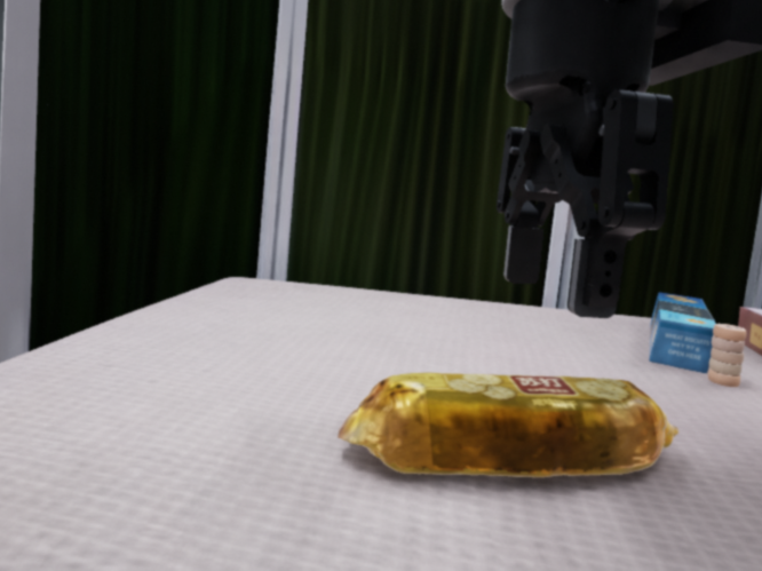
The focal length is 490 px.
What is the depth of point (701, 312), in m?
0.546
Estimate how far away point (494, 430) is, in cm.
25.7
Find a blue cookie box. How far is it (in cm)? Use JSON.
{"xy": [684, 328], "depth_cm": 48.7}
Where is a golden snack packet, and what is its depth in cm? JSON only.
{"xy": [597, 436], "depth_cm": 26.6}
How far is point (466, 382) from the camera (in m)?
0.283
